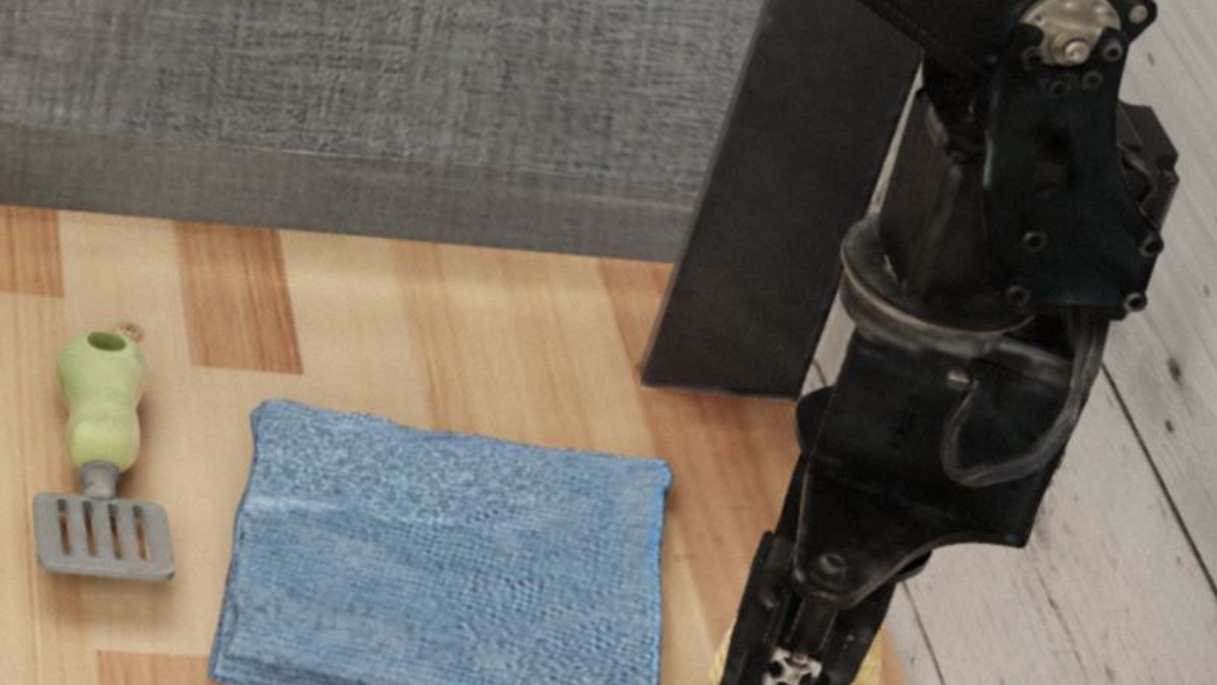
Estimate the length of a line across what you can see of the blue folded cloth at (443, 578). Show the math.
True span ≈ 10.5 cm
Endpoints: (232, 543), (661, 615)
Apparent span = sqrt((661 - 232)^2 + (615 - 543)^2) = 435 px
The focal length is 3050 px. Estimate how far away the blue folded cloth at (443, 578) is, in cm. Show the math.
Distance from the camera = focal length * true span / apparent span = 3050 * 10.5 / 435 = 73.6 cm
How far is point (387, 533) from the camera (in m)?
0.740
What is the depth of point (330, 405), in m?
0.787
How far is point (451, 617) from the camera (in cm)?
71.9
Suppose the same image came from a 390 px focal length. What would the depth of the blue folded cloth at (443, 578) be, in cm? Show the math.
Distance from the camera = focal length * true span / apparent span = 390 * 10.5 / 435 = 9.4 cm
